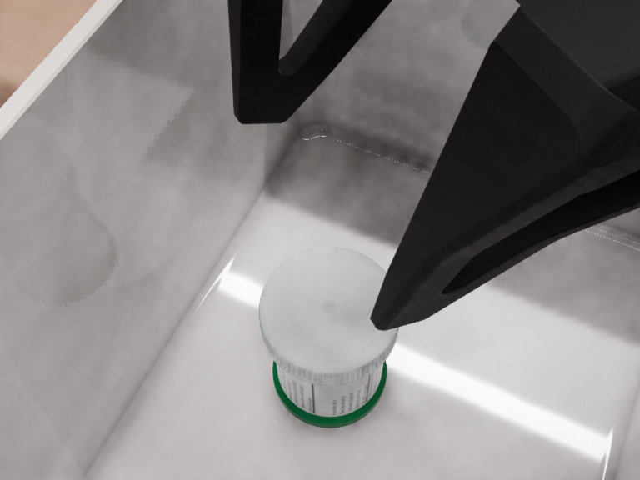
Prompt: Next: depth of the spot at (168, 160) minus depth of the spot at (583, 149).
Response: 5.4 inches

Prompt: Next: depth of the spot at (412, 172) minus depth of the spot at (212, 132).
Response: 2.5 inches

Prompt: Next: depth of the spot at (85, 338) minus depth of the spot at (595, 194).
Response: 3.1 inches

